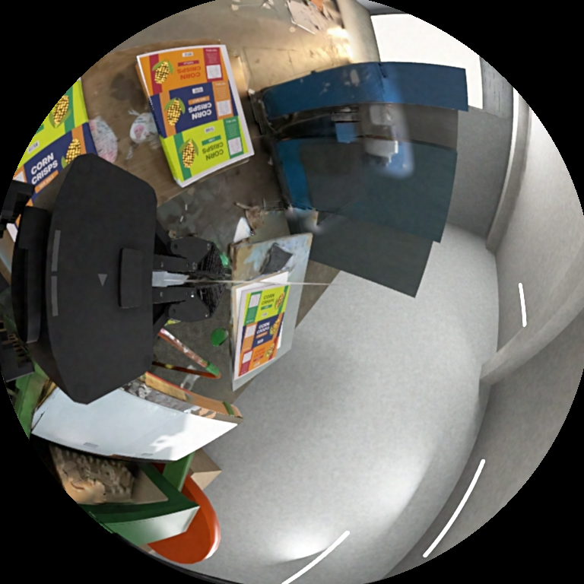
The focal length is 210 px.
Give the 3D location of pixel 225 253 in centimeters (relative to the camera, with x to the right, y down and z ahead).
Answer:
(-54.8, -31.6, 163.3)

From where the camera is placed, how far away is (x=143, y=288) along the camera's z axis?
68 mm

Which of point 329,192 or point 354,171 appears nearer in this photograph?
point 354,171

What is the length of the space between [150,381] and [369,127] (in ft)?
6.05

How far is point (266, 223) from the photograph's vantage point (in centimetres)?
187.1

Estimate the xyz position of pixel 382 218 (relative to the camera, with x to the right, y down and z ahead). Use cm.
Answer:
(68.4, -55.2, 139.7)

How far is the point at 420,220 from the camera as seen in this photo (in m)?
1.20

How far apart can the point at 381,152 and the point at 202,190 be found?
122.8cm

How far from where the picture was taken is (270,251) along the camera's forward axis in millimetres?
890

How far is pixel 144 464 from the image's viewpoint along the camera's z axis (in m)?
0.77

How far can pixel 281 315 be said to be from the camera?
108.1 cm

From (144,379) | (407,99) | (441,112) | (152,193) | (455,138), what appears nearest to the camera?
(152,193)

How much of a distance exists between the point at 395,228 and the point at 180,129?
57.82 inches

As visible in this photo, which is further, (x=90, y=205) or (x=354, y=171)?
(x=354, y=171)

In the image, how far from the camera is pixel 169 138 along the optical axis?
0.41 m

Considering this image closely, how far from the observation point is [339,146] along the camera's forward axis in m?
1.17

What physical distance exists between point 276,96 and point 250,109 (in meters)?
0.24
